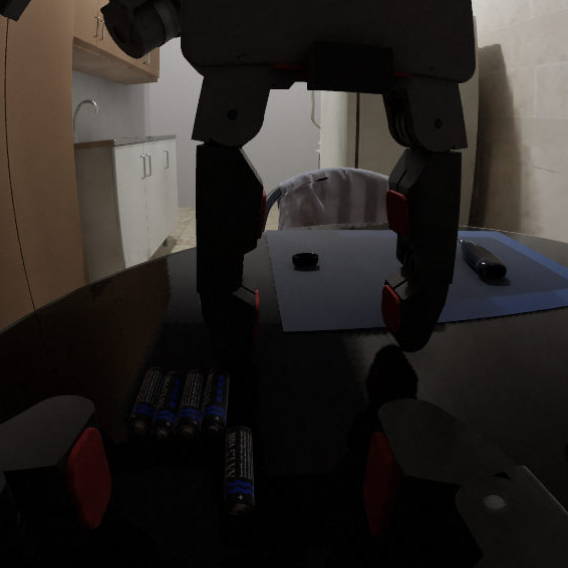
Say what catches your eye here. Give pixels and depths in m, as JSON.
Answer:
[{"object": "black tapered utensil", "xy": [481, 259], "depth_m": 0.397}]

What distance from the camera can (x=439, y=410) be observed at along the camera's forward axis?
0.12m

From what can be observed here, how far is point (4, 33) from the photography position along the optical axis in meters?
0.62

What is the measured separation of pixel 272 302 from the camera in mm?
339

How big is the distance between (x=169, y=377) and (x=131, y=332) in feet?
0.29

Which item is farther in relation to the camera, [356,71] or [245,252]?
[245,252]

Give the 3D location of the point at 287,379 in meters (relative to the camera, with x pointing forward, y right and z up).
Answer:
(0.236, 0.003, -0.065)

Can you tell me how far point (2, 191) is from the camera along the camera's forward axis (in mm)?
801

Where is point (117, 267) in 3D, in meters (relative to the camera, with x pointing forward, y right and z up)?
(1.548, -0.782, 0.067)

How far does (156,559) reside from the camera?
0.371ft

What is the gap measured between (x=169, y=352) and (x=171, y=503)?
0.13 meters

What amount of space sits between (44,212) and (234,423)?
124.4cm

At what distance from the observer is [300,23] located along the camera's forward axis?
152 millimetres

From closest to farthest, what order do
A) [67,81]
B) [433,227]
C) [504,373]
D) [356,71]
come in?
[356,71] < [433,227] < [504,373] < [67,81]

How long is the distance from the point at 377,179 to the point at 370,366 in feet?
2.21

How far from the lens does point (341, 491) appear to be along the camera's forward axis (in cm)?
15.5

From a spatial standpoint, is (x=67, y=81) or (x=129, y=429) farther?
(x=67, y=81)

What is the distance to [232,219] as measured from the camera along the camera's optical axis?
196mm
